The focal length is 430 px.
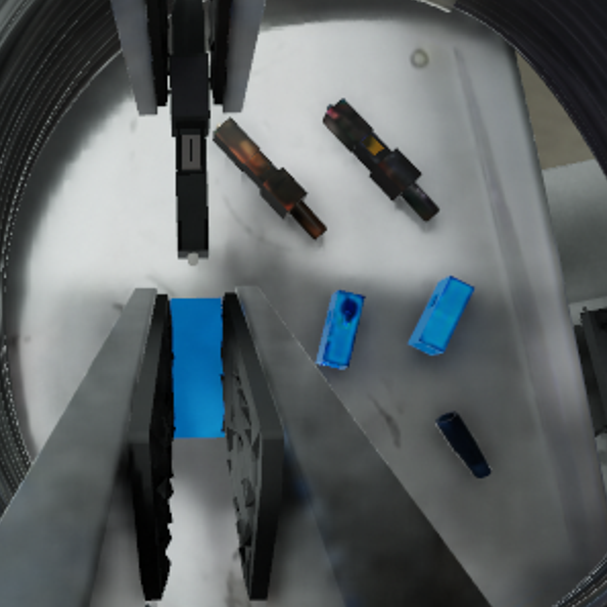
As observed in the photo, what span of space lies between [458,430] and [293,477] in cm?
14.0

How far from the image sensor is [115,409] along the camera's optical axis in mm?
35

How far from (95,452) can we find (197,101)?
0.078 m

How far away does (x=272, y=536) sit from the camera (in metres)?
0.039

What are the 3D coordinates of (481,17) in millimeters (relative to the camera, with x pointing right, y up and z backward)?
(56, 100, -206)

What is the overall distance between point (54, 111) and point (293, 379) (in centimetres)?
15.6

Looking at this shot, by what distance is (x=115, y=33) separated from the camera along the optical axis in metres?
0.157

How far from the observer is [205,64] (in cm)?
9.1

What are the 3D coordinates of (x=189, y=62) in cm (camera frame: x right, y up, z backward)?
(-2.5, 4.5, -9.0)

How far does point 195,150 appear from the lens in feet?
0.286

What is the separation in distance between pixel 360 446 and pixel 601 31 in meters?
0.195

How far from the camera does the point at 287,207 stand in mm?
165

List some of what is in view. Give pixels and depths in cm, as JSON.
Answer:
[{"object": "black connector", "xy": [191, 99], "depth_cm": 8.9}, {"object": "blue housing", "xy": [442, 305], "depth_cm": 17.1}]

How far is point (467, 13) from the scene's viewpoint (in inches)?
8.17

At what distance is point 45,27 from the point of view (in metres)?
0.129
